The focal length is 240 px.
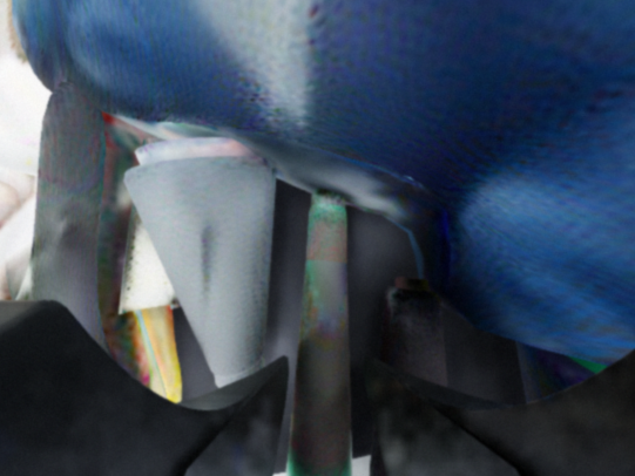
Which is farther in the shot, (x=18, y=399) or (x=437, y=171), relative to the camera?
(x=437, y=171)

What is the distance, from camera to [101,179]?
4.60 inches

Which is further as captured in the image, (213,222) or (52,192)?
(52,192)

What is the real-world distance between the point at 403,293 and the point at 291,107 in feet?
0.278

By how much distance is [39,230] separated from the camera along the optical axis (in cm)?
13.3

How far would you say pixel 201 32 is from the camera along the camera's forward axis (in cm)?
6.6

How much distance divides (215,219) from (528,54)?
0.318ft

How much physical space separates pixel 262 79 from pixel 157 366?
0.150 metres

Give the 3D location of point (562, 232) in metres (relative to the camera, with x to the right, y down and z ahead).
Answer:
(0.064, -0.001, 0.064)

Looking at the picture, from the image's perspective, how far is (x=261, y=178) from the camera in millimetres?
104

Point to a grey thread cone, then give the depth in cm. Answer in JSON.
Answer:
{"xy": [220, 246], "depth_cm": 9.6}

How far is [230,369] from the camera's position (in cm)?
11.1

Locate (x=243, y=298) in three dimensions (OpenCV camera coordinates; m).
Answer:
(-0.032, 0.026, 0.106)

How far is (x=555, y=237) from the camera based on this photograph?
0.066m

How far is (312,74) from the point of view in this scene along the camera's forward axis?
64mm

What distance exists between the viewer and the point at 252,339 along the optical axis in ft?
0.374

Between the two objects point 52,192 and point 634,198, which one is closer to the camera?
point 634,198

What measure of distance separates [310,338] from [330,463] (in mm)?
50
